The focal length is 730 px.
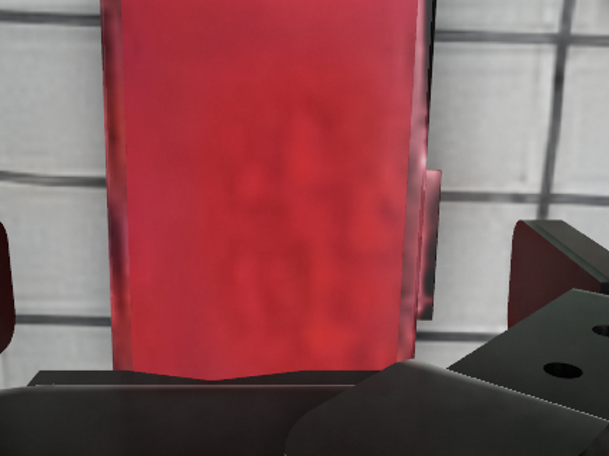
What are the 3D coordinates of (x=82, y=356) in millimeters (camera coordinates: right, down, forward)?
(-58, 34, 190)

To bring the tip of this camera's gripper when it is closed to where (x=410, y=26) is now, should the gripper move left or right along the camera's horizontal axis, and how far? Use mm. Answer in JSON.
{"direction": "right", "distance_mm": 30}

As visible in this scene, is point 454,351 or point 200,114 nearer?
point 200,114

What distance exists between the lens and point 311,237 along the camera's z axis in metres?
0.167

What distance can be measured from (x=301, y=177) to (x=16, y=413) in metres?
0.114

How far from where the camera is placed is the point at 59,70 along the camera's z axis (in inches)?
6.84

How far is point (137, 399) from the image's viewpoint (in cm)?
5.7

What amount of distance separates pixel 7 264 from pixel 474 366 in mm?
97

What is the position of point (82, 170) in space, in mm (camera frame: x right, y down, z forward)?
(-55, -14, 179)

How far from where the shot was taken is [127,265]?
0.169m

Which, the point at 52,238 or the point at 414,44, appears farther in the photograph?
the point at 52,238

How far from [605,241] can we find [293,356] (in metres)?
0.082

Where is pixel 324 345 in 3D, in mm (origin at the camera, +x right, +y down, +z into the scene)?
(5, 28, 173)

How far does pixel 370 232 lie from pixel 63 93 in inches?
3.18

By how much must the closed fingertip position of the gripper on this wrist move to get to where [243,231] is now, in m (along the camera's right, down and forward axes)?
(-0.007, -0.006, 0.037)

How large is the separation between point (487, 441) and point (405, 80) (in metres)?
0.132

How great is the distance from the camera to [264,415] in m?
0.054

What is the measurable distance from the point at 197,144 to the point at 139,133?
0.013m

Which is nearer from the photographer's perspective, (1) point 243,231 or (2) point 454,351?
(1) point 243,231

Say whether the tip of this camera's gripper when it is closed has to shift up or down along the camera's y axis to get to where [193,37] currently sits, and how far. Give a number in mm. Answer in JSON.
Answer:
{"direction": "up", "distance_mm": 48}

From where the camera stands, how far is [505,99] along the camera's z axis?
0.173 m

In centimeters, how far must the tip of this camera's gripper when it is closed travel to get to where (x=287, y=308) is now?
4.3

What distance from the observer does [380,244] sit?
0.167 meters

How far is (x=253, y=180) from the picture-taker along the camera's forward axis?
0.164 metres

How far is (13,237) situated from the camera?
183mm
